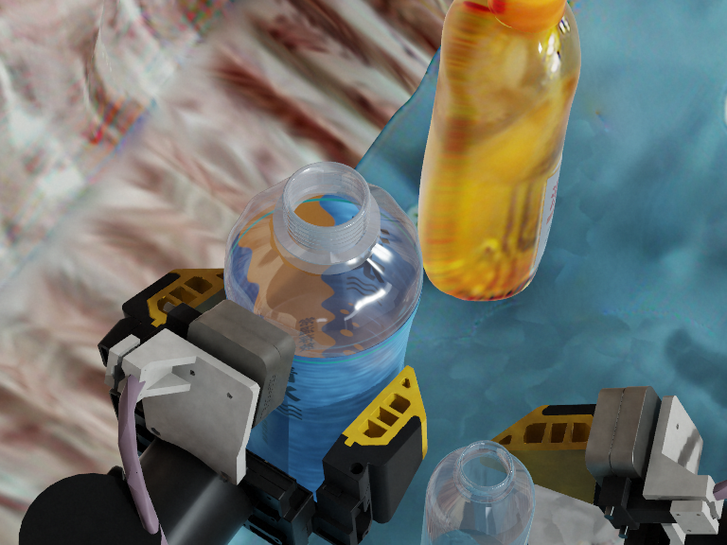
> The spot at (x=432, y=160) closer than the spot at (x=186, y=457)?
Nope.
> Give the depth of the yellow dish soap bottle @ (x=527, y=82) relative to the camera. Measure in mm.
900 millimeters.
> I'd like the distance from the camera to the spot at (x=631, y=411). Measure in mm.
813 millimeters.
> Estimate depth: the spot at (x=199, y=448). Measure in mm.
832 millimeters.
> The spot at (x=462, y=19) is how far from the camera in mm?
915 millimeters.
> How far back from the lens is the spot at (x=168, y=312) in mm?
816 millimeters.
